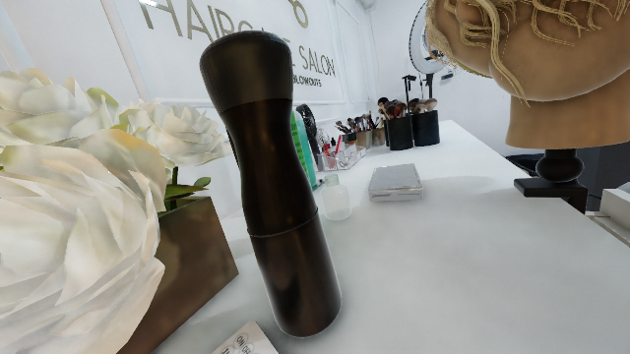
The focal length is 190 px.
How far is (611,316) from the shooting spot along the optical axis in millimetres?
103

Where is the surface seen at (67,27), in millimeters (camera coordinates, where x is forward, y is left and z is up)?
(303, 396, 240)

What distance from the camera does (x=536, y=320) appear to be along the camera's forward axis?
108mm

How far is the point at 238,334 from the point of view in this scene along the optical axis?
121 mm

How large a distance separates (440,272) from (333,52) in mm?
1295

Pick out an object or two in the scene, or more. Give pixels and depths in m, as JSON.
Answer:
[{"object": "dark spray bottle", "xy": [304, 288], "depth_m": 0.116}, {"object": "small clear bottle", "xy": [340, 199], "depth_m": 0.257}, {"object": "clear plastic cases", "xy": [407, 180], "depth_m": 0.300}]

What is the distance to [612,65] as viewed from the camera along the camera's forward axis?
0.426 ft

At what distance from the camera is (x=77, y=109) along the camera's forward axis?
0.114 metres

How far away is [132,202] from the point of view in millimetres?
91

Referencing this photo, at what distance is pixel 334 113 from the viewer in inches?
43.89

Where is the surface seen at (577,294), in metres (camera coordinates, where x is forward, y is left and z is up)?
(0.116, -0.161, -0.072)

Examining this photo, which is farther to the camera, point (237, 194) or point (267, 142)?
point (237, 194)

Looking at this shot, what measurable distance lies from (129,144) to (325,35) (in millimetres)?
1257

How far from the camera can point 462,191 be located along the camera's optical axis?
272mm

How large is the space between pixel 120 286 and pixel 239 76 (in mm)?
114

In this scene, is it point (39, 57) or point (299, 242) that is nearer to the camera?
point (299, 242)

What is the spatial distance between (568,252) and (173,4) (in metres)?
0.744

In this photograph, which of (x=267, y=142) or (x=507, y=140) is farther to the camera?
(x=507, y=140)
